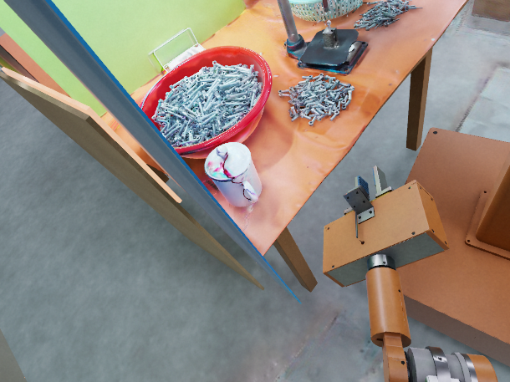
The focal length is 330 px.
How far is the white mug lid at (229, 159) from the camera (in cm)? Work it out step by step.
Actual size: about 9.1 cm
Edges: (207, 175), (248, 148)
Size in pixels = sqrt((248 - 207)^2 + (175 - 148)^2) = 49 px
Distance = focal length * actual size / size in pixels = 330 * 9.1 / 49 = 61.3 cm
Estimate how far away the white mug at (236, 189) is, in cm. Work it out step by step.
Actual size: about 7.8 cm
Edges: (224, 196), (258, 177)
Size in pixels = sqrt((258 - 224)^2 + (196 - 177)^2) = 39 px
Distance = focal length * actual size / size in pixels = 330 * 7.8 / 39 = 66.0 cm
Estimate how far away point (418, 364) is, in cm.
31.2
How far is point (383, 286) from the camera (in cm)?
38.1
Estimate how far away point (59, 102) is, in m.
0.571
